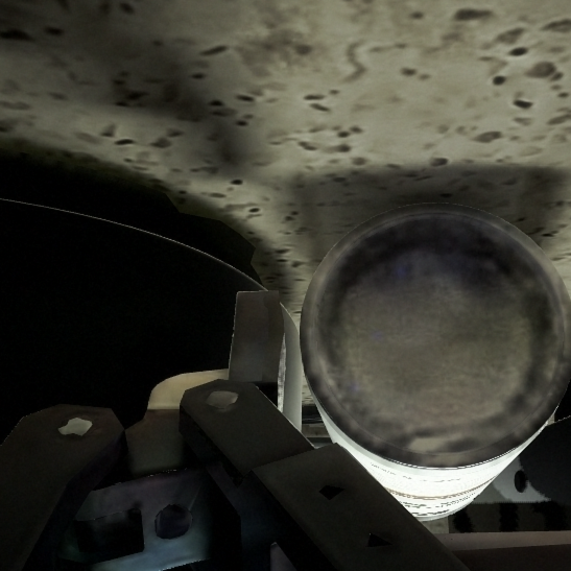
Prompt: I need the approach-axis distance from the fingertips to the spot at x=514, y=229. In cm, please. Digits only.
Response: 0.9

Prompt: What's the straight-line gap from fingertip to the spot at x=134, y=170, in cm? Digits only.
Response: 6.5

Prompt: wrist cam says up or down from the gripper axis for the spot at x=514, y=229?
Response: up

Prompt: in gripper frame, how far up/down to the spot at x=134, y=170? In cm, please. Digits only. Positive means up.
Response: 2.9

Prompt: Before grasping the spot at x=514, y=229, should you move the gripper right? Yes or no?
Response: yes

